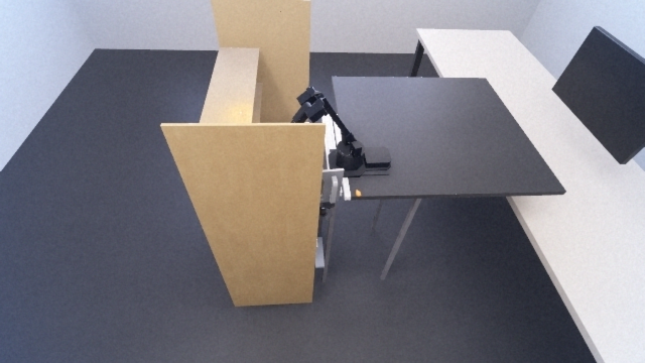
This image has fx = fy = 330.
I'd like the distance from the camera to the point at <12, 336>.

1.58 meters.

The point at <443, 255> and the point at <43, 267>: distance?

2.29 meters.

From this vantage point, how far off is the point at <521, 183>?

1.22 meters.

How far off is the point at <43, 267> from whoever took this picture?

1.81 meters.

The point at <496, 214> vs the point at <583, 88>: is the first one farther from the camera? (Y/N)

Y.

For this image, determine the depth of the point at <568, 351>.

1.67 meters.

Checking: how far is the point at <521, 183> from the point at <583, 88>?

0.76 meters.

